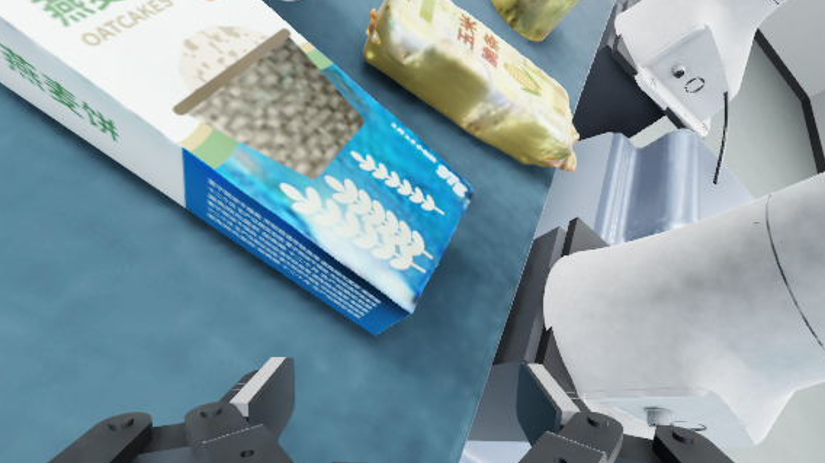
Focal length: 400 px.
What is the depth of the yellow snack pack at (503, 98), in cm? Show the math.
Real size ≈ 17.9 cm
Opposite edges: (379, 9), (572, 148)
Size in pixels = √((572 - 379)² + (148 - 9)²) = 238 px
Depth = focal length · real size / size in pixels = 400 · 17.9 / 238 = 30.1 cm
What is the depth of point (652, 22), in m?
0.53
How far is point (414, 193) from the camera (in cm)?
21.5
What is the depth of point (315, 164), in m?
0.19
